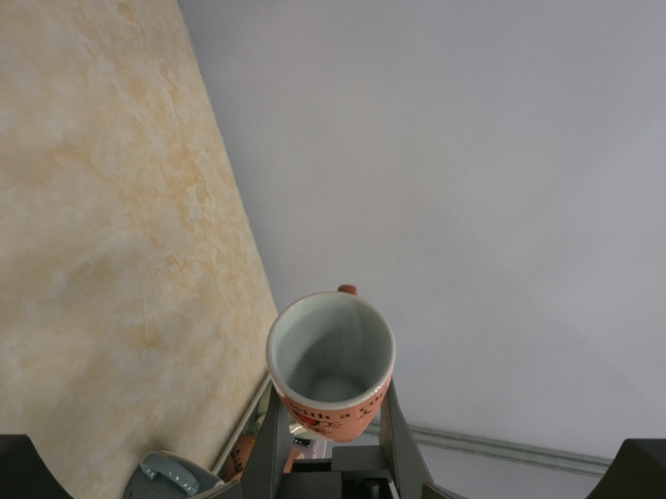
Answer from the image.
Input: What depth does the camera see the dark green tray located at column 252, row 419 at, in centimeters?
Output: About 57.4 cm.
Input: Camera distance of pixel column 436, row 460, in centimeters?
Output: About 77.5 cm.
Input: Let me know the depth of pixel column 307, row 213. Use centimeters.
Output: About 55.1 cm.
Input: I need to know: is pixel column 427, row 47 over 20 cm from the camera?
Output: Yes.
